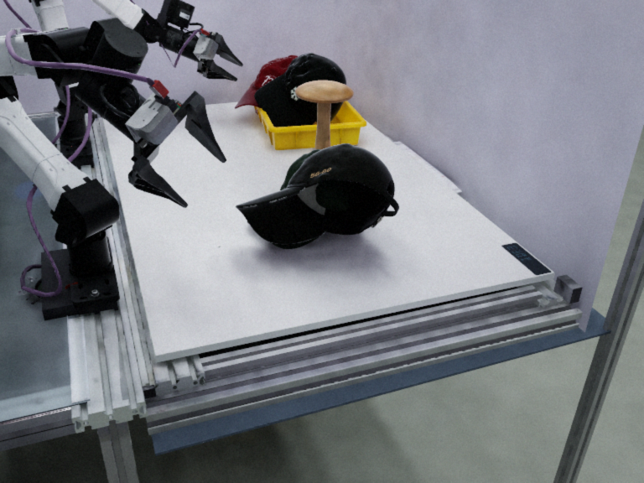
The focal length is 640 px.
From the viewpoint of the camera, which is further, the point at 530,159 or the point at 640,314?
the point at 640,314

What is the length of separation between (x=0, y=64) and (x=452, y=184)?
0.956m

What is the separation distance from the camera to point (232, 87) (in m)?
1.965

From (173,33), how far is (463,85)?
0.719m

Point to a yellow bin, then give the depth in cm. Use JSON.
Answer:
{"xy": [280, 139], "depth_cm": 157.4}

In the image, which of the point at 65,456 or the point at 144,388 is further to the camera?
the point at 65,456

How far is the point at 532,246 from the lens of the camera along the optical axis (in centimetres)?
120.0

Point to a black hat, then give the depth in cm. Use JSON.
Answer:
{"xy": [370, 196], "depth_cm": 116.1}

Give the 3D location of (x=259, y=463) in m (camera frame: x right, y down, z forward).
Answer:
(-0.167, 0.593, 1.699)

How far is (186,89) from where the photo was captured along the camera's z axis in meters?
1.918

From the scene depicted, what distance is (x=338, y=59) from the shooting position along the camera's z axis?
6.520 ft

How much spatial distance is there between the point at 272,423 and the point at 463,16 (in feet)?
2.966

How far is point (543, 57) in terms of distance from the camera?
1093 millimetres

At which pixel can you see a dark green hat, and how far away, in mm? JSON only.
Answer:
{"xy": [332, 195], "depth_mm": 1169}

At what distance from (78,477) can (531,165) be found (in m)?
1.346

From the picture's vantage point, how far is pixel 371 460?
5.636 ft

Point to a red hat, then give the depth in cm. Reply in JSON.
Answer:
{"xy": [266, 77], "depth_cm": 173.7}

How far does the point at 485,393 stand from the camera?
195.5 centimetres

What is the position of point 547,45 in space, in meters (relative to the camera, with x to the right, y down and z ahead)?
(0.383, -0.333, 1.081)

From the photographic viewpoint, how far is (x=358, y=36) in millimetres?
1816

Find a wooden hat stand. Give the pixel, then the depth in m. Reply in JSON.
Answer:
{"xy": [325, 88], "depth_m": 1.290}

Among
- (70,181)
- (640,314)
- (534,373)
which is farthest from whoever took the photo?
(640,314)
